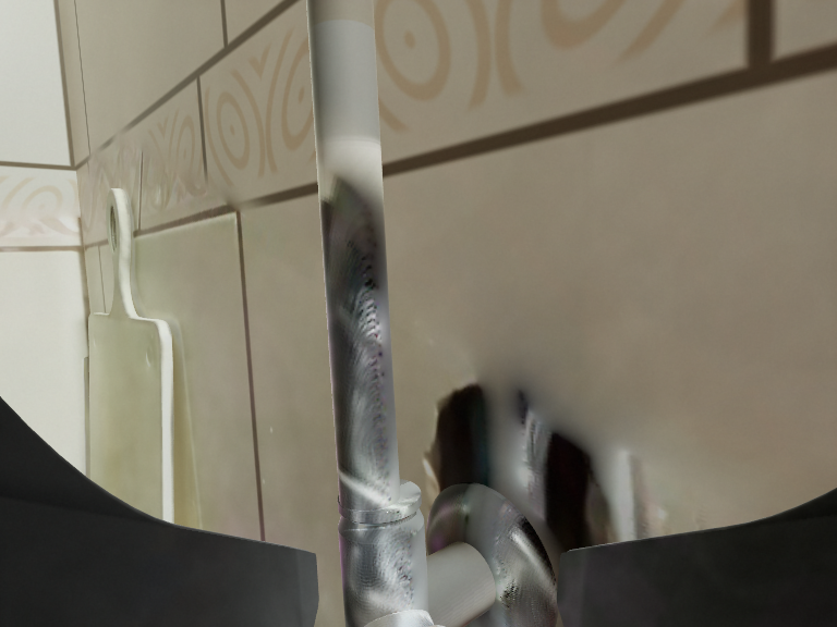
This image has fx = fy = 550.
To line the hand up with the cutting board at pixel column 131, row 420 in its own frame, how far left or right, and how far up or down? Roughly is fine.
left: 24 cm and down: 14 cm
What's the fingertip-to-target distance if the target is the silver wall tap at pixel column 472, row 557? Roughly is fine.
7 cm
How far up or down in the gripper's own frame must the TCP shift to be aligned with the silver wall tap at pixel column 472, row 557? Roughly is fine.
down: 4 cm
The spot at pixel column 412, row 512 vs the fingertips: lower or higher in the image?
higher
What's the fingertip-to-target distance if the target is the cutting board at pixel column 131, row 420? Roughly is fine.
43 cm
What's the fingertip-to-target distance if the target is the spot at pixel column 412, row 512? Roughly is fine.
3 cm
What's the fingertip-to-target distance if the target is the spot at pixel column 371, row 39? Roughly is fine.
12 cm
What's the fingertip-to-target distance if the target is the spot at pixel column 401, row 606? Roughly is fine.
4 cm
